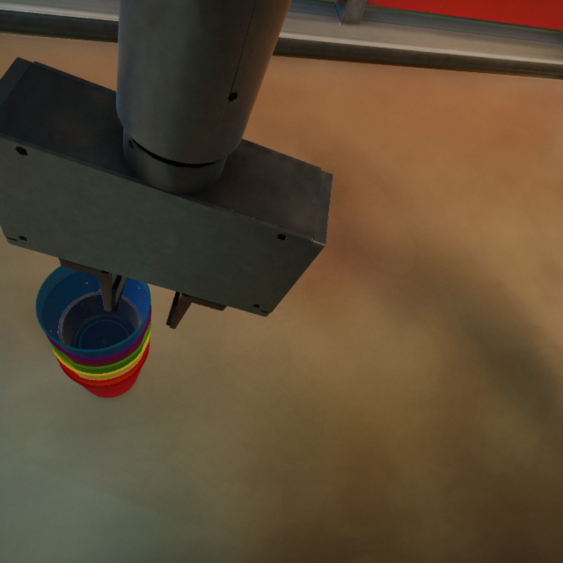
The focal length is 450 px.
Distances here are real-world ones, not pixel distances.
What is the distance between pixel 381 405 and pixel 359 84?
1.865ft

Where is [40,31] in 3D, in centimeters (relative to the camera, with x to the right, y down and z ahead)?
(-36.3, -37.6, 67.3)

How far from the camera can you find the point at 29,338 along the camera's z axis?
17.83 inches

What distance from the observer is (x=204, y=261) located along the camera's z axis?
219 millimetres

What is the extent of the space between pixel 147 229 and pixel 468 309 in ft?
1.728

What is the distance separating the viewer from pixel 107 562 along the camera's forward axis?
384mm

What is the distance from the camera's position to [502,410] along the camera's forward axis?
0.555 metres

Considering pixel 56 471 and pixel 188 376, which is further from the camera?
pixel 188 376

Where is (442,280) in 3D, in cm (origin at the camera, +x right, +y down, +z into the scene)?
(22.7, -0.2, 63.0)

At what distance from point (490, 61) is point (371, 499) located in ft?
2.958

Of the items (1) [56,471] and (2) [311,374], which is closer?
(1) [56,471]

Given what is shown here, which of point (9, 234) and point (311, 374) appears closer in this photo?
point (9, 234)

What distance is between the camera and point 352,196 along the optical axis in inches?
26.03

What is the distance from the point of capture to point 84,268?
249 millimetres

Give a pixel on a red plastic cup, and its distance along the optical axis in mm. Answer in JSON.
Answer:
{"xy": [128, 382], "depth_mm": 402}

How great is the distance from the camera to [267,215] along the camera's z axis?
190 mm

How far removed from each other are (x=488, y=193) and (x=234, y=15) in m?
0.727

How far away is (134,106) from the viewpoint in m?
0.147
